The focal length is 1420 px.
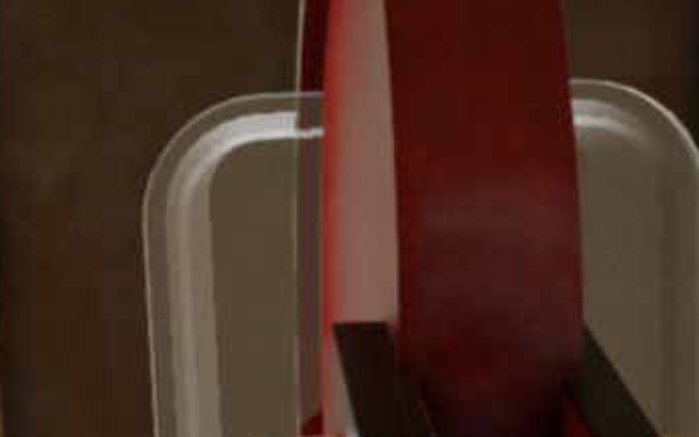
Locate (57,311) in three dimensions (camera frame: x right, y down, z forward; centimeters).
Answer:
(-7.1, 2.3, 34.2)

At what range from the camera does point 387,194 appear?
16.3 cm

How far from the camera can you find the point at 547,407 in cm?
15.5

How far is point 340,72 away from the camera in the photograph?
0.834 ft

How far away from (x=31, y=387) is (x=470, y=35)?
0.21m

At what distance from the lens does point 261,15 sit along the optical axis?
0.34 m

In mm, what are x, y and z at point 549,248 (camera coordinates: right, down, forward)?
(21, 3, 155)

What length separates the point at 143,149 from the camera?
0.34 metres

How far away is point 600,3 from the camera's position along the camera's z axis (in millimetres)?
341

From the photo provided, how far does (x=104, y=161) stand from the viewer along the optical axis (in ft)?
1.11

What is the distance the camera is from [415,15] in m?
0.16

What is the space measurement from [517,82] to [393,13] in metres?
0.02

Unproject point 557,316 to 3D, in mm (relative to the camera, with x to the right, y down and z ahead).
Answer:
(22, 10, 154)

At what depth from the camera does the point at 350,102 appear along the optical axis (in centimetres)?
23.9
